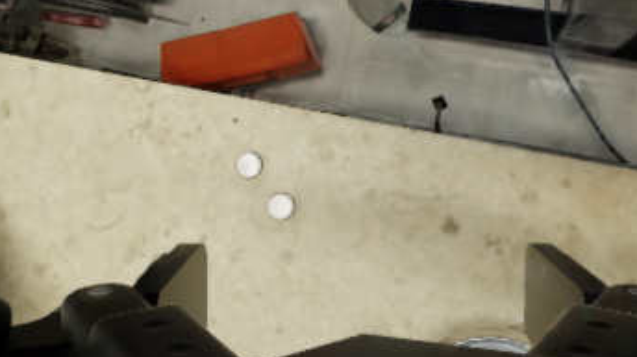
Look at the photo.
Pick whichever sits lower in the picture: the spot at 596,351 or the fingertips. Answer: the spot at 596,351
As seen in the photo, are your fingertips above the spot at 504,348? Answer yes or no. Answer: yes
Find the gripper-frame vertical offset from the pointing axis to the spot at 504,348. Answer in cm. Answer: down by 8.7 cm
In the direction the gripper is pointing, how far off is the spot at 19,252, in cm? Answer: around 22.1 cm
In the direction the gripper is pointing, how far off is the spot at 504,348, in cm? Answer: around 16.4 cm
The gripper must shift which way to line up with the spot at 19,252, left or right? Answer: left
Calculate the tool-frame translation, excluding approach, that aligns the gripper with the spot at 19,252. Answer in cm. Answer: left by 19.9 cm, down by 5.4 cm
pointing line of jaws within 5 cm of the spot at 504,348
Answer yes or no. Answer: no
